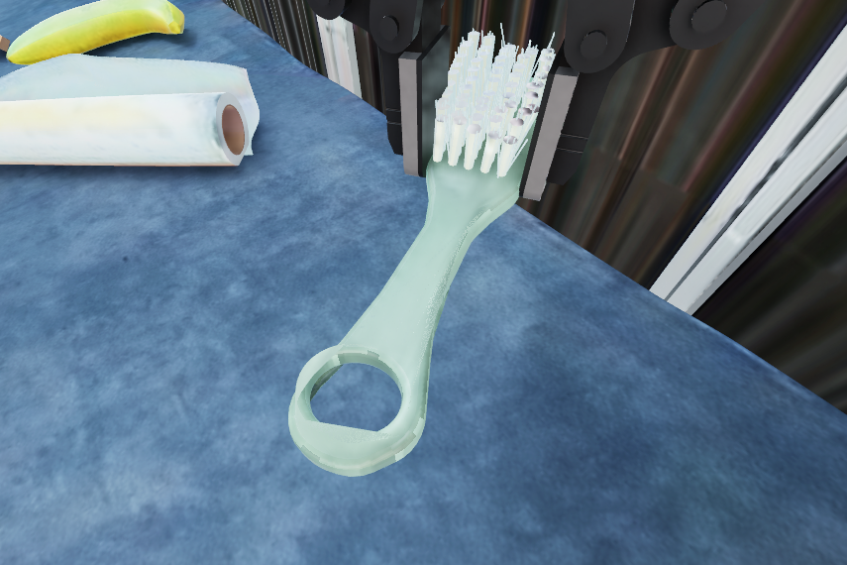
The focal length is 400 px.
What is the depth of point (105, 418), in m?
0.20
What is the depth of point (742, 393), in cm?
17.6
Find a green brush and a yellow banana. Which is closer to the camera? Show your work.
Green brush: pixel (476, 109), depth: about 12.0 cm
Yellow banana: pixel (49, 40), depth: about 41.9 cm
Compare the depths: 12.0 < 41.9
Closer: green brush
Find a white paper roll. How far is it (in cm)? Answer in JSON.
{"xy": [158, 120], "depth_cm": 27.9}
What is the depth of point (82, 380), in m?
0.21
